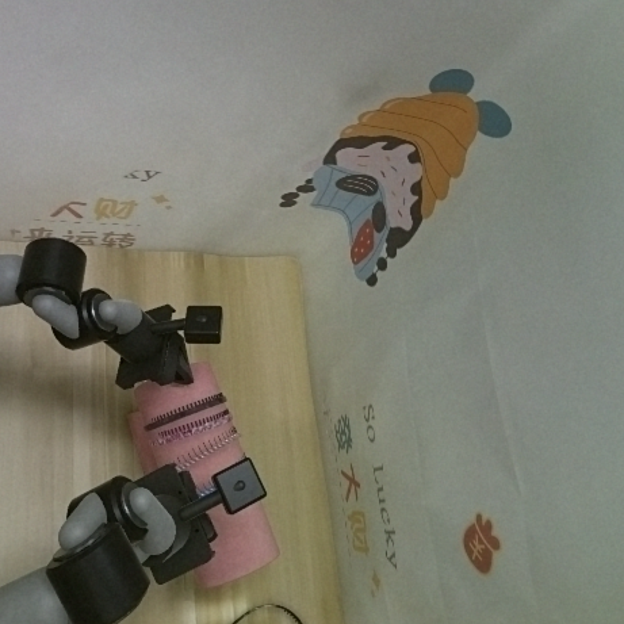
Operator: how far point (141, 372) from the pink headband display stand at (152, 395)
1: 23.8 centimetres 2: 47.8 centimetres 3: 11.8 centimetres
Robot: 3
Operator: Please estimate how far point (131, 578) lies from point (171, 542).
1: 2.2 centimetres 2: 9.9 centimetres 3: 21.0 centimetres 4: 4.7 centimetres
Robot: 2
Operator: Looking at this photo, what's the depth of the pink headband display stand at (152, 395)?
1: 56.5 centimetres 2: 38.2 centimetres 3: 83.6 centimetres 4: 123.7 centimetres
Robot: 3
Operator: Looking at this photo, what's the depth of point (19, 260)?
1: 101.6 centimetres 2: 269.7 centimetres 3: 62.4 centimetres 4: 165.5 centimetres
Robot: 3
